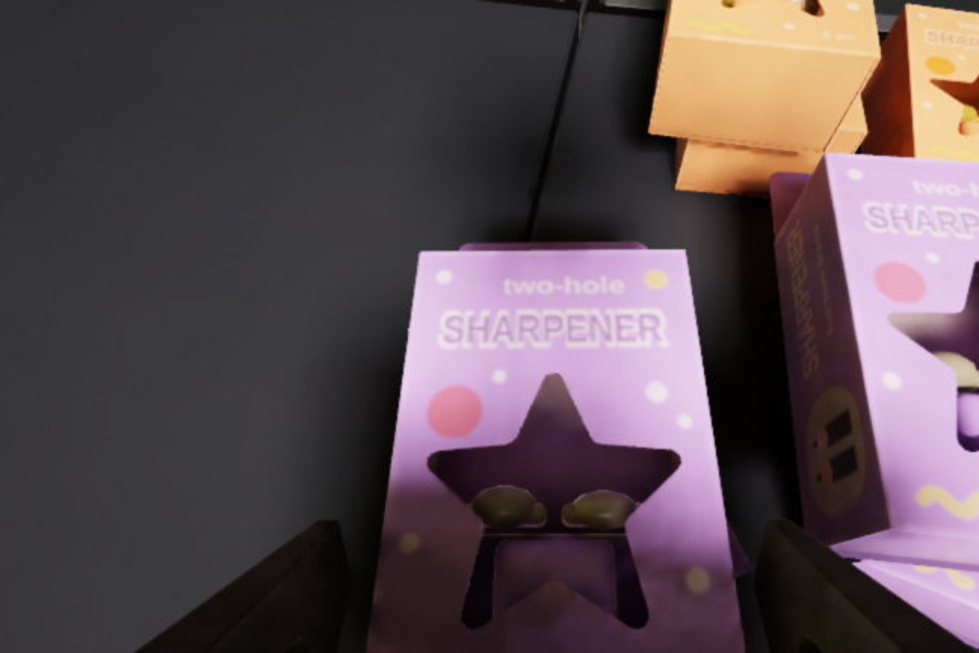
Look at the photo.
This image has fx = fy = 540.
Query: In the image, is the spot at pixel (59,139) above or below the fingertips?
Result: above
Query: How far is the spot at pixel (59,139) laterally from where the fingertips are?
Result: left: 0.188 metres
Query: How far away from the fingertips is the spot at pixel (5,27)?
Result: 0.334 metres
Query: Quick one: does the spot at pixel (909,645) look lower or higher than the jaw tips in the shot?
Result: lower
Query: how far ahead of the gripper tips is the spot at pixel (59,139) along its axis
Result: 0.158 metres
